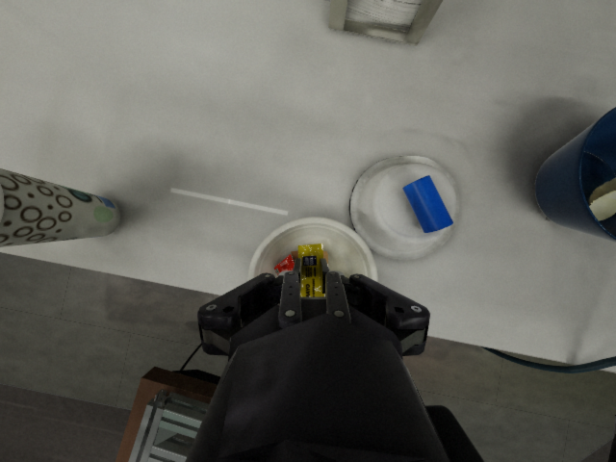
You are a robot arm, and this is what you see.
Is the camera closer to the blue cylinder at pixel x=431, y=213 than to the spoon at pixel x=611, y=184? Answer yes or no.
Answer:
yes
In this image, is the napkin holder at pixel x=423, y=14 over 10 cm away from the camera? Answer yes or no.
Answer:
yes
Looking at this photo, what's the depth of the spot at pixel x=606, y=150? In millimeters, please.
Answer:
The spot at pixel x=606, y=150 sits 256 mm from the camera.
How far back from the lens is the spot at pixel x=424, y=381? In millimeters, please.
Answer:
In camera coordinates, the spot at pixel x=424, y=381 has a depth of 1108 mm.
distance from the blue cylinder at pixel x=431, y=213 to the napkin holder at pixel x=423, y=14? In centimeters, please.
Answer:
In the real scene, the blue cylinder at pixel x=431, y=213 and the napkin holder at pixel x=423, y=14 are separated by 26.4 cm, point to point.
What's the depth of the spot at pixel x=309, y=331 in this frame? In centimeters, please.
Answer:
Looking through the camera, the spot at pixel x=309, y=331 is about 5.6 cm away.
